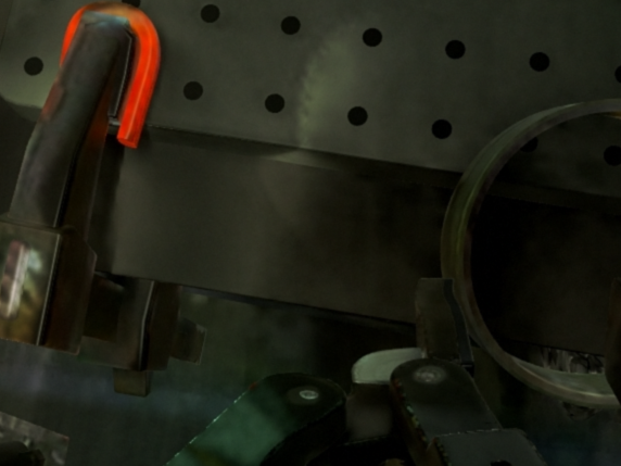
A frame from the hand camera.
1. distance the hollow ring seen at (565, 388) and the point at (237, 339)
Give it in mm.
About 893mm.
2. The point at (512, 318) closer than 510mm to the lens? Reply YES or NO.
YES.
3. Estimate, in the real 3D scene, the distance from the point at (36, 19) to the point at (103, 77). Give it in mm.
About 43mm.
